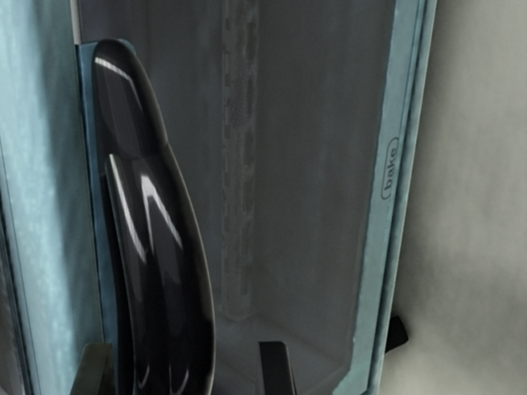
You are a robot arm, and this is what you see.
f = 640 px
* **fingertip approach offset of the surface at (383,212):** 115 mm
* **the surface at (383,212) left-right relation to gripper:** right
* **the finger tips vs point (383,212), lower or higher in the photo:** lower
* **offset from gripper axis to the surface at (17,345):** left by 52 mm, down by 11 mm
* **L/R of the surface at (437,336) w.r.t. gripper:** right
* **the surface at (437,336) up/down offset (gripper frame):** down by 88 mm
